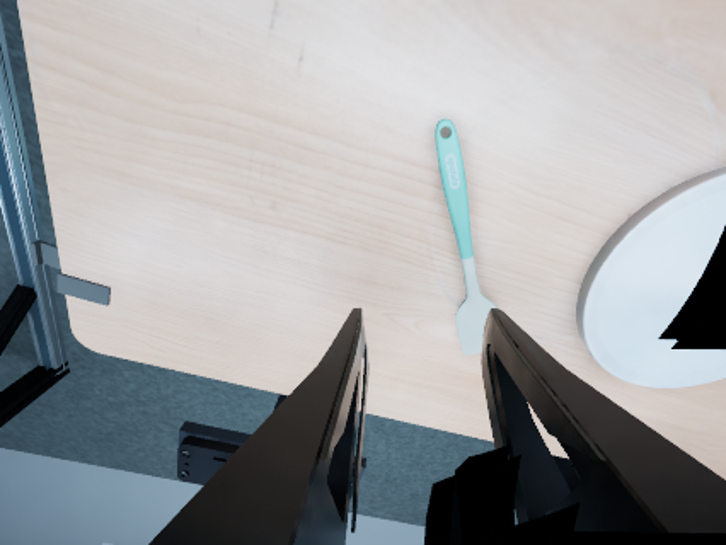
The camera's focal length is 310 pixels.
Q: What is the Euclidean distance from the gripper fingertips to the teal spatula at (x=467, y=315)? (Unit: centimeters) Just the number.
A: 17.7
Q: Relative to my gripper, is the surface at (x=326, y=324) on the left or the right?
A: left
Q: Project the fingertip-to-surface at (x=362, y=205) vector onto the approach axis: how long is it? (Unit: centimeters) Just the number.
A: 14.2
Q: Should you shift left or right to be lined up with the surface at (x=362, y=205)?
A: left
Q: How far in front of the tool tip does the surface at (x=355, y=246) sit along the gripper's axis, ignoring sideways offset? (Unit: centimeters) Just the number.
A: 13.4
